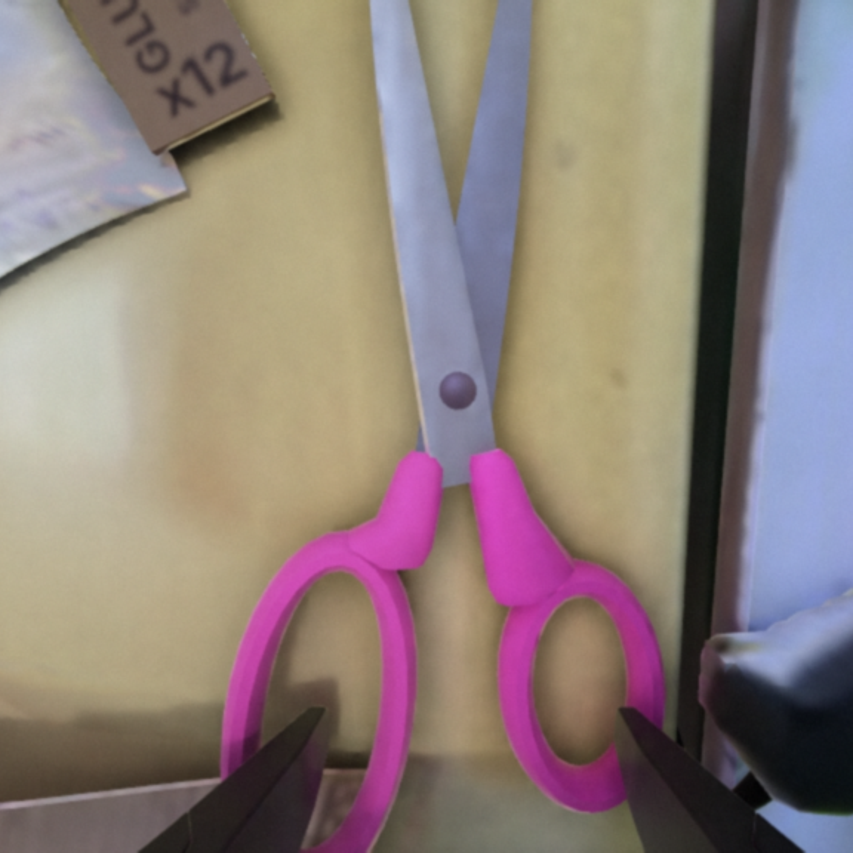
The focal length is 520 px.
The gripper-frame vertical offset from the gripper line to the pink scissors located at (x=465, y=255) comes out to 10.1 cm up.
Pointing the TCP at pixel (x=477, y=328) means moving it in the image up.
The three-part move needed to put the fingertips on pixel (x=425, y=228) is 1.0 cm left, 10.7 cm up and 2.6 cm forward.
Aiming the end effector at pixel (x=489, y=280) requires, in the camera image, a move up.
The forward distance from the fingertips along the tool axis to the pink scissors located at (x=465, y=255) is 2.9 cm.
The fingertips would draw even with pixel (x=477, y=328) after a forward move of 2.5 cm.
